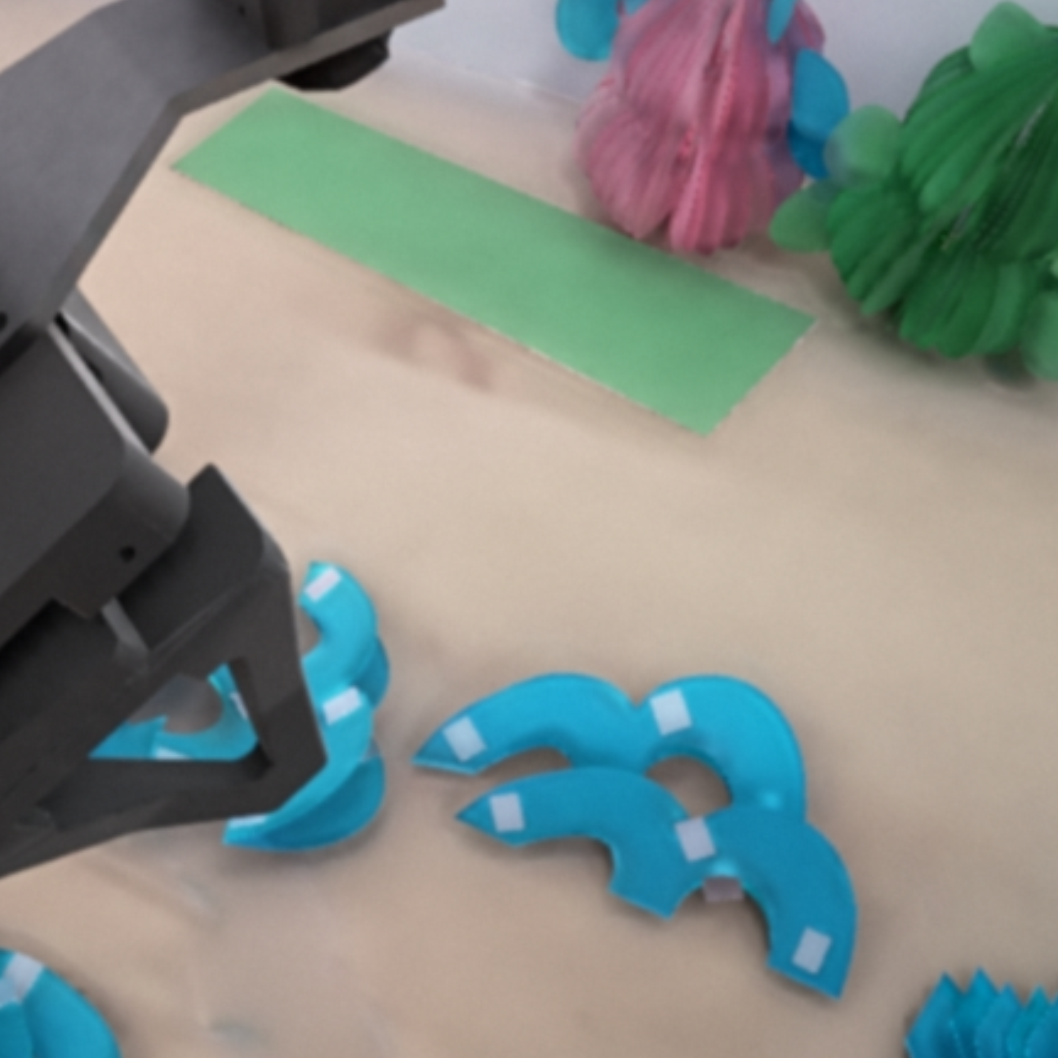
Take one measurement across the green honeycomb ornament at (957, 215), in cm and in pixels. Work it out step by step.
Real size ≈ 9.4 cm
Endpoints: (906, 337), (1040, 22)
Apparent size = √((1040 - 906)² + (337 - 22)²) = 342 px
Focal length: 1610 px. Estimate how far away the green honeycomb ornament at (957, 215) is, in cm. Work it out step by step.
Depth = focal length · real size / apparent size = 1610 · 9.4 / 342 = 44.3 cm
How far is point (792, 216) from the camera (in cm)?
50.0
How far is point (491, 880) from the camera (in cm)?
37.9
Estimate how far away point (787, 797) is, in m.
0.387
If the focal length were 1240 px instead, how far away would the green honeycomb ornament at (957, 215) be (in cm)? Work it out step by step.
Depth = focal length · real size / apparent size = 1240 · 9.4 / 342 = 34.1 cm
